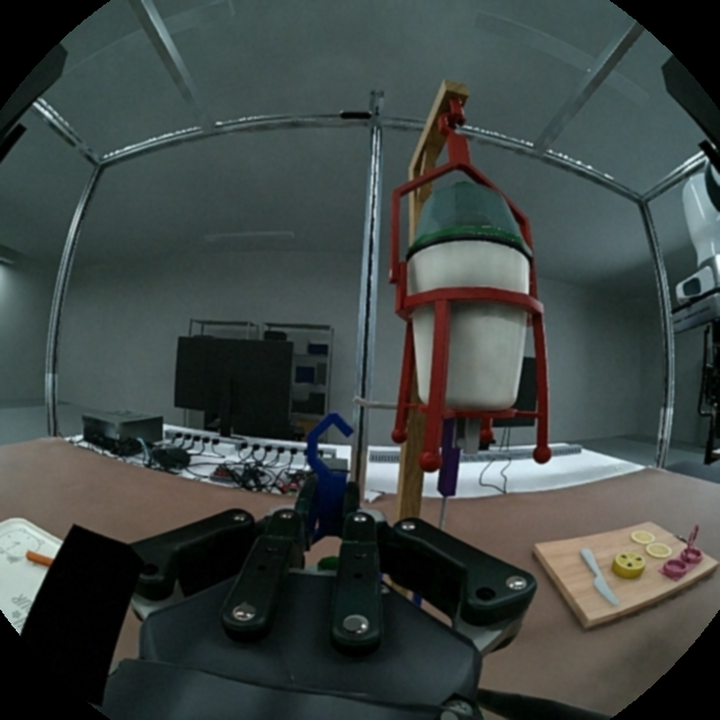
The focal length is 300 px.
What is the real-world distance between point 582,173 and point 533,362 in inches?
36.27

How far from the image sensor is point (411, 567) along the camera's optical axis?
0.306ft

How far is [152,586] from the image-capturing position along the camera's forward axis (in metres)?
0.052

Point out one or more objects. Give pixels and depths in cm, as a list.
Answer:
- wooden cutting board (574,575): 30.7 cm
- lemon (623,563): 27.0 cm
- blue hanger (330,502): 13.6 cm
- dome (460,197): 14.5 cm
- red hanger (434,419): 12.8 cm

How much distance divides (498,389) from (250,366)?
128.7 centimetres

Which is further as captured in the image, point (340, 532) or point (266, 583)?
point (340, 532)

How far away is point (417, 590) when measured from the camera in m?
0.087

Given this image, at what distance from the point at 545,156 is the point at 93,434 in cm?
195.1

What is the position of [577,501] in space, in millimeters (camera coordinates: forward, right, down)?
(630, 614, 398)

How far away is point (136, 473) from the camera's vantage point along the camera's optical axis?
66.6cm

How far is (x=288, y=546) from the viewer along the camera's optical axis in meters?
0.079

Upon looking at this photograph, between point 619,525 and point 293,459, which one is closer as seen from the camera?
point 619,525

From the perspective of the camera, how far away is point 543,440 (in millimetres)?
132

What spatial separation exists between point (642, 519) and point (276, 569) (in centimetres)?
87.1

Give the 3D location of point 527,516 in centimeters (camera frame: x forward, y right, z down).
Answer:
(59.1, 40.9, 38.4)

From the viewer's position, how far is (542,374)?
137mm

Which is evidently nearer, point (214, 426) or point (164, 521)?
point (164, 521)

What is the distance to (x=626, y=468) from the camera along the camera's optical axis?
0.851 metres
